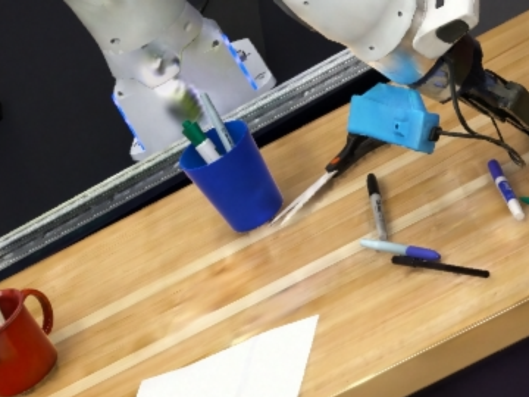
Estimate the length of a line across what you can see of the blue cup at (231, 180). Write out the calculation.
Actual span ~ 7.3 cm
Edge pixels: (208, 199), (262, 155)
Span in pixels = sqrt((262 - 208)**2 + (199 - 155)**2) = 70 px
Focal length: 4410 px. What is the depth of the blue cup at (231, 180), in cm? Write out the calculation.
Depth = focal length * actual span / span in pixels = 4410 * 7.3 / 70 = 459.9 cm
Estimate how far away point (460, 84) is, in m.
4.319
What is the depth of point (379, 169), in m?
4.569
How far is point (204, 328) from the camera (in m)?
4.490
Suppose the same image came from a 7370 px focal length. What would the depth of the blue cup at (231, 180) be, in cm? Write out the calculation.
Depth = focal length * actual span / span in pixels = 7370 * 7.3 / 70 = 768.6 cm
